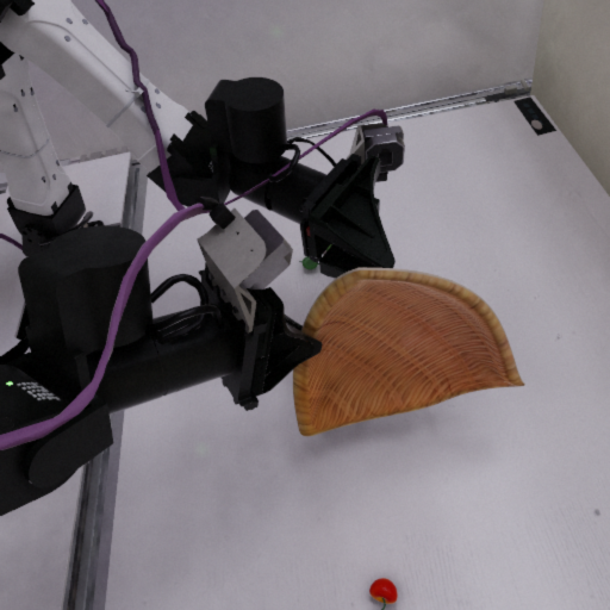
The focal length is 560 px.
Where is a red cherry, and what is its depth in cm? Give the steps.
Location: (377, 590)
Endpoints: (374, 599), (394, 584)
Span in the image = sqrt((394 - 374)^2 + (599 - 584)^2) = 25 px
True span ≈ 2.2 cm
Depth = focal length * true span / span in the image = 560 * 2.2 / 25 = 49.3 cm
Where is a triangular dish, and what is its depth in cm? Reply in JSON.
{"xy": [402, 319], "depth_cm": 52.4}
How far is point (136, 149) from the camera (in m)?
0.573
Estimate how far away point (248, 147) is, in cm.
53.5
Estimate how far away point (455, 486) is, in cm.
57.4
